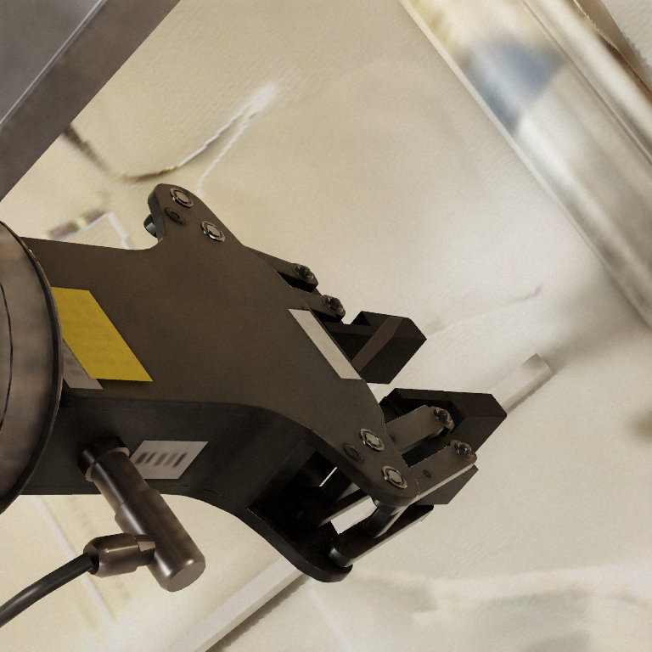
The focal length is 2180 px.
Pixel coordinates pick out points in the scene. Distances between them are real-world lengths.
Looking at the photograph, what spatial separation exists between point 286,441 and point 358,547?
0.031 meters

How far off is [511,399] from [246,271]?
106 millimetres

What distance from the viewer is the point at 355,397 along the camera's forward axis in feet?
1.440

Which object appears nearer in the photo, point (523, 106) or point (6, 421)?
point (6, 421)

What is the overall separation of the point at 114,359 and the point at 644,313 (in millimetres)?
186

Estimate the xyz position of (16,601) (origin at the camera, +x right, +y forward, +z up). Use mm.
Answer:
(-53, 372, -47)

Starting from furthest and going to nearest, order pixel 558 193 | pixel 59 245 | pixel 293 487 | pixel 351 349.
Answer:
pixel 558 193 > pixel 351 349 > pixel 293 487 > pixel 59 245

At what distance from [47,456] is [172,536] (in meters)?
0.026

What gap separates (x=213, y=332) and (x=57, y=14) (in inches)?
4.57

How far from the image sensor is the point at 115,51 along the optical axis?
0.322 m

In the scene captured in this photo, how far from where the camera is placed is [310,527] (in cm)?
43.3

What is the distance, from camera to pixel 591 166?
0.543 m

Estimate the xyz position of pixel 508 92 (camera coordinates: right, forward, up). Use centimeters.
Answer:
(4.7, 55.9, 6.0)

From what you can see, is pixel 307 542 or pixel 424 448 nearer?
pixel 307 542

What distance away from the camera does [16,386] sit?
355 millimetres

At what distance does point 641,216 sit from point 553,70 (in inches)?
1.90

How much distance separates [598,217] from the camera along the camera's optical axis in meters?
0.540

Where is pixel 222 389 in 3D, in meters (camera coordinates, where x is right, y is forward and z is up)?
(-0.019, 0.406, -0.012)

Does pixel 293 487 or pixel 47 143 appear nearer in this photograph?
pixel 47 143

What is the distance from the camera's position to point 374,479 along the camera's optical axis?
1.368ft

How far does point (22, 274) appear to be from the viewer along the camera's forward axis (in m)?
0.362

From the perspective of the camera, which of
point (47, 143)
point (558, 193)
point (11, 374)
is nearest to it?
point (47, 143)

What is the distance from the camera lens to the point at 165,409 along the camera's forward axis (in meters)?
0.392
